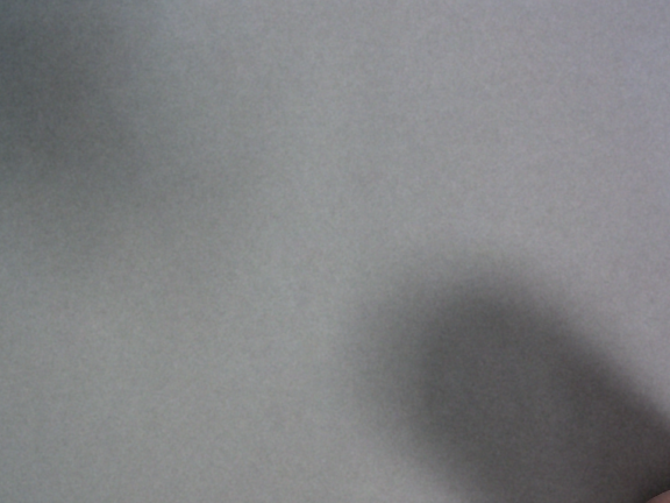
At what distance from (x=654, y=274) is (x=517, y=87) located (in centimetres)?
5.5

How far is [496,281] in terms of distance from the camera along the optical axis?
244 millimetres

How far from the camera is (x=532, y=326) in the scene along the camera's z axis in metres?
0.24

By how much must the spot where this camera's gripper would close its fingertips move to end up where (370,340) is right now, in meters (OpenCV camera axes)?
(0.008, 0.017, 0.146)

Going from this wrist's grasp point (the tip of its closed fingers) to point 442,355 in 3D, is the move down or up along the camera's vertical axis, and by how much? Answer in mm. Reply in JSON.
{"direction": "down", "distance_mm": 21}

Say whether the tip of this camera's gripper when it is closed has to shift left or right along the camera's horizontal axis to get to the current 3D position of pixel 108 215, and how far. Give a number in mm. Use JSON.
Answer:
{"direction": "left", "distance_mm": 53}

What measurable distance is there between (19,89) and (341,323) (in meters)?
0.10

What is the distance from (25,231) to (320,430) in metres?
0.08

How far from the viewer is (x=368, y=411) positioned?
24.0 centimetres

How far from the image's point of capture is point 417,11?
0.840ft

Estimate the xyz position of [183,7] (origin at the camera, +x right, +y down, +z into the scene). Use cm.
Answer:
(-3.7, -5.9, 25.8)

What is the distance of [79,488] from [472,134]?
0.12 metres

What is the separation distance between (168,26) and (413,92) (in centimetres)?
6.1

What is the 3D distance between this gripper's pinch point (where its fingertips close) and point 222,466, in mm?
152

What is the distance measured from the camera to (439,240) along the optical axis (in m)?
0.25

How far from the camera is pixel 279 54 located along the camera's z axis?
0.26 m

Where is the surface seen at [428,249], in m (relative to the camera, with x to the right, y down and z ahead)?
(0.022, 0.000, 0.246)

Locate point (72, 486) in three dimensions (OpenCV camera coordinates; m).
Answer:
(-0.059, 0.052, 0.239)

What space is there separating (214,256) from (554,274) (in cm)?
7.9

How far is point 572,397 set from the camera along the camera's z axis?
0.24 meters

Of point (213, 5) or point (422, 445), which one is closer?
point (422, 445)

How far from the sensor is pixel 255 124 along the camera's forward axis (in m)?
0.25

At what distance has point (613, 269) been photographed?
0.24 metres
